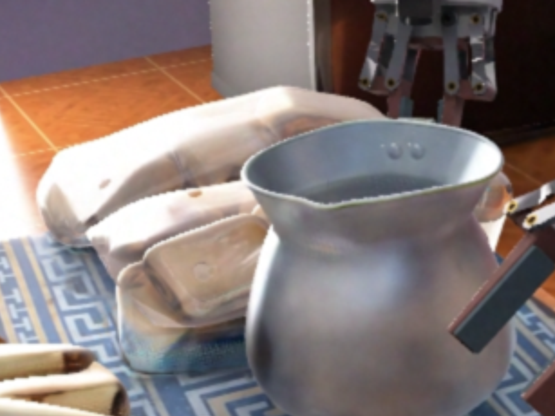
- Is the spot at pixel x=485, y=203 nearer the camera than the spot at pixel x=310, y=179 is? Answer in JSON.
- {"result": false}
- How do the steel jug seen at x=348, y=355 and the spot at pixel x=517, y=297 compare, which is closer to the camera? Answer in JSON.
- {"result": "spot at pixel x=517, y=297"}
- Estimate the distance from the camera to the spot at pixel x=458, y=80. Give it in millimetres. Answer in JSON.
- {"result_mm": 982}
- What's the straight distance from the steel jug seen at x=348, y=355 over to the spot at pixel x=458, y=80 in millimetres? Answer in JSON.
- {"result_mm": 223}
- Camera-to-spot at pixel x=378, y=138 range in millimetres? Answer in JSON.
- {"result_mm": 957}
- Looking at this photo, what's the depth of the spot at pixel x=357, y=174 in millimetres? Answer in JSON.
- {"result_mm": 960}
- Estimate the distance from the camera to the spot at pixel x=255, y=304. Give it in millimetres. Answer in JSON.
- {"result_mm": 911}
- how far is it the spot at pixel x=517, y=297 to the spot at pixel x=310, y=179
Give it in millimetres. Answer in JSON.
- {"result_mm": 244}
